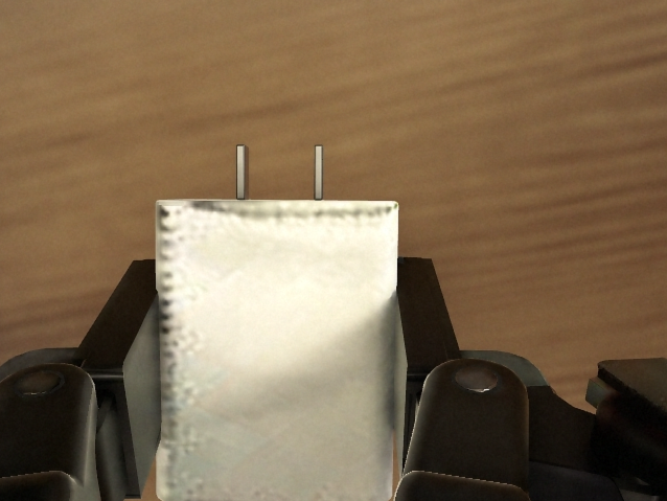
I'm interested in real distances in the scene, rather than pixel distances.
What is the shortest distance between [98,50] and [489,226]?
4.00 inches

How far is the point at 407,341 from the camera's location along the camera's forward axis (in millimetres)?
99

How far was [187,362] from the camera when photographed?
0.370 ft

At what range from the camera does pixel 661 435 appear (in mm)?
75

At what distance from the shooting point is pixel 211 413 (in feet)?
0.372

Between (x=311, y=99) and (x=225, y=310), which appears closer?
(x=225, y=310)

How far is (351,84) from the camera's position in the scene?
0.172m

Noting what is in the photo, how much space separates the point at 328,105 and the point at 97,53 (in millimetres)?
55

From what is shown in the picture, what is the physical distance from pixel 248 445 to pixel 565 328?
0.345ft

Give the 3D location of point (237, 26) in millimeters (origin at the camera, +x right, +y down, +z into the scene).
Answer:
(-22, -51, 169)

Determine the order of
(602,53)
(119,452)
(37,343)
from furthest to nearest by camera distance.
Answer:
1. (37,343)
2. (602,53)
3. (119,452)

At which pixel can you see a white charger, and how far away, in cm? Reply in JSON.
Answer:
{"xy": [273, 412], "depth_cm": 11.3}

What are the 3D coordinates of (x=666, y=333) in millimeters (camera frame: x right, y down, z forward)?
(85, 21, 189)

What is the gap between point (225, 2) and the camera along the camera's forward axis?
0.549ft

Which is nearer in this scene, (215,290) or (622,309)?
(215,290)

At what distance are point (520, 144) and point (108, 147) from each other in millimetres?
99

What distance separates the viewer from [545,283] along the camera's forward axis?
18.6cm

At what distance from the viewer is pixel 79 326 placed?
0.190 metres
